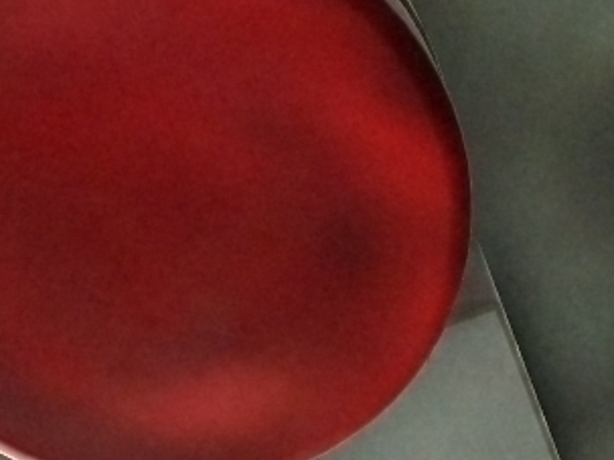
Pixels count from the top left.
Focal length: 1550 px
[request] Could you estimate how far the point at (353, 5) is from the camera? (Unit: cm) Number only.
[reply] 9.9
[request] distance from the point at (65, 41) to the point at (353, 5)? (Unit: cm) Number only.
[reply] 1.9
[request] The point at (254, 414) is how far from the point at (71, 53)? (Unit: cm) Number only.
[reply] 2.9
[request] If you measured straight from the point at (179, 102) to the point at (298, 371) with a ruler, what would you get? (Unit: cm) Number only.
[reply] 2.1
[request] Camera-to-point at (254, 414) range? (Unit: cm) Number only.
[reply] 11.0
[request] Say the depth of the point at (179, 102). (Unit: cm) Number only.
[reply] 10.1
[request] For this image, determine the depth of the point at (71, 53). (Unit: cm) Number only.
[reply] 10.0
